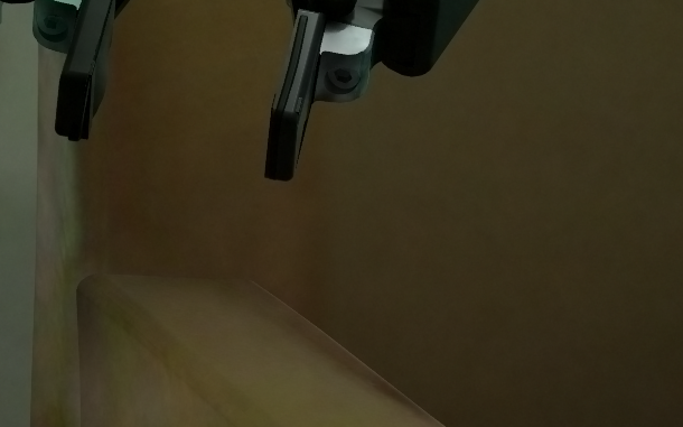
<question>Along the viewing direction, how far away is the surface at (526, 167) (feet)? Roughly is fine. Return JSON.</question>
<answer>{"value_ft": 10}</answer>
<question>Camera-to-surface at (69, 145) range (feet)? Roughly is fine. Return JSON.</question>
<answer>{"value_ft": 9}</answer>
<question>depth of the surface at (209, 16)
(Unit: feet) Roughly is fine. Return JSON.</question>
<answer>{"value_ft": 9}</answer>
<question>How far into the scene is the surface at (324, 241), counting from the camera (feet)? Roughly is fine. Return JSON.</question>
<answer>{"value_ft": 9}</answer>
